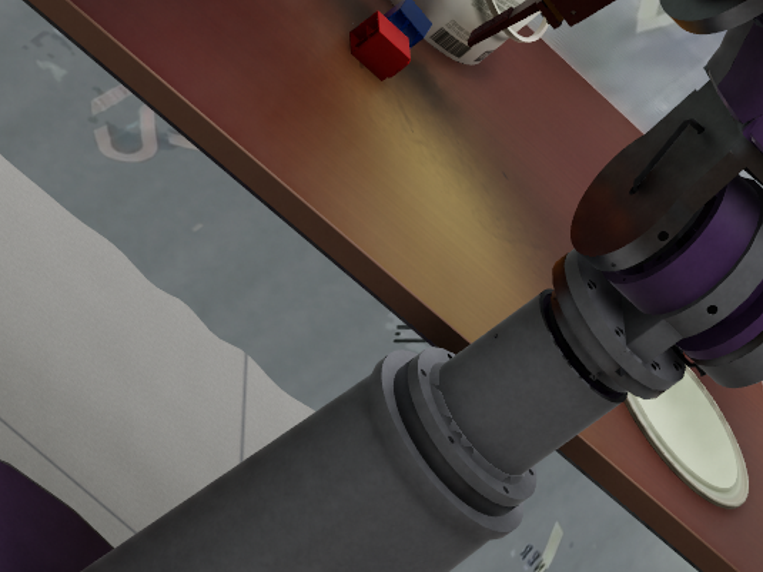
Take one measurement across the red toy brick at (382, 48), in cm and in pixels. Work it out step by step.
Actual size ≈ 5.1 cm
Edge pixels: (359, 25), (402, 68)
Size in pixels = √((402 - 359)² + (68 - 25)²) = 61 px
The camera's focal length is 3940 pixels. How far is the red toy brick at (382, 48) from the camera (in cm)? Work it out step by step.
Depth = focal length · actual size / size in pixels = 3940 · 5.1 / 61 = 329.4 cm
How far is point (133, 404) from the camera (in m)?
4.178
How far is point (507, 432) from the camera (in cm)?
287.9
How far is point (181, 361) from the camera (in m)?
4.331
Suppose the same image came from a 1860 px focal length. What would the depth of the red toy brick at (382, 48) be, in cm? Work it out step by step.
Depth = focal length · actual size / size in pixels = 1860 · 5.1 / 61 = 155.5 cm
